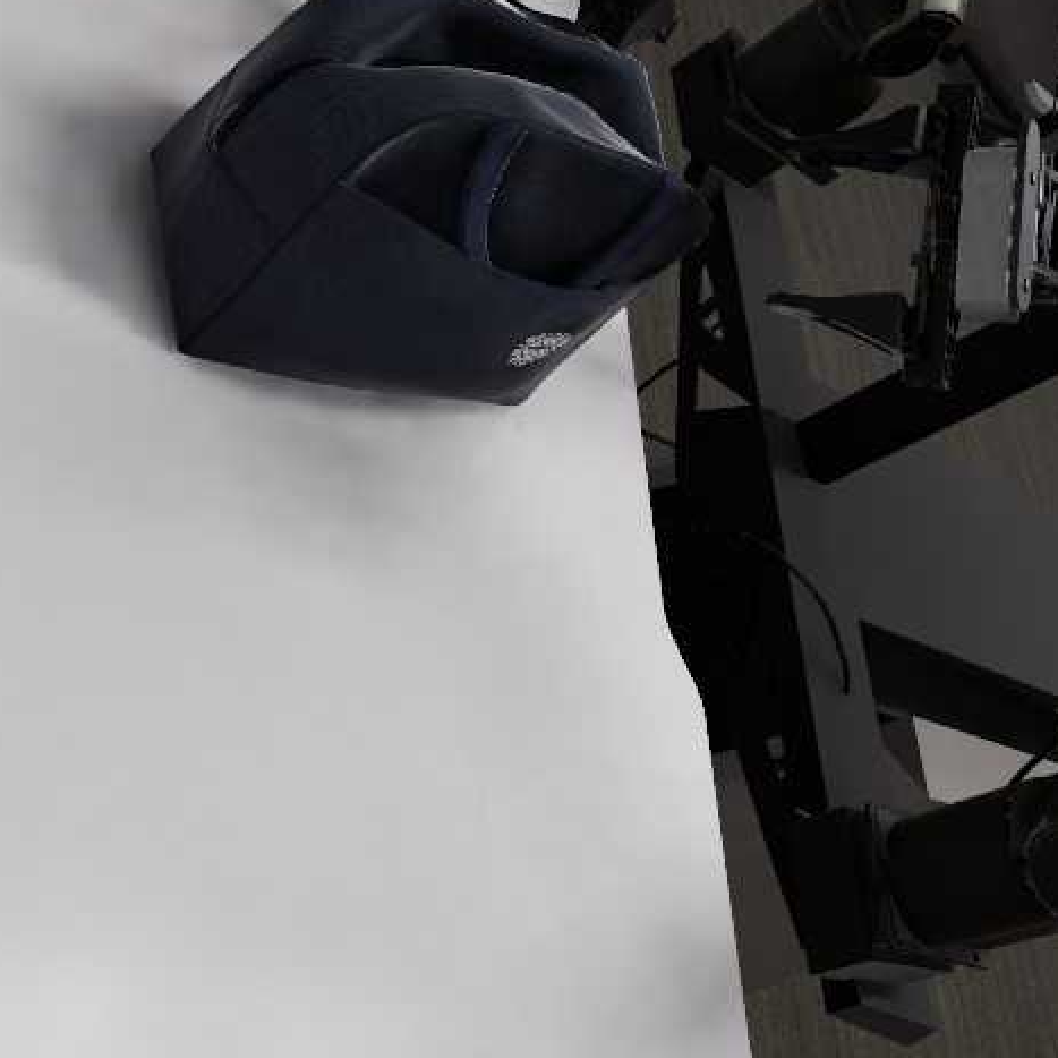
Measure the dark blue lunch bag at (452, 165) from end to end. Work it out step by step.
Real span ≈ 24.0 cm
Endpoints: (231, 366), (596, 36)
Apparent span = √((596 − 231)² + (366 − 36)²) = 492 px
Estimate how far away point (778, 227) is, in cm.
124.2
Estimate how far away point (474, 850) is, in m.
0.69
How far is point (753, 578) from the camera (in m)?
1.06
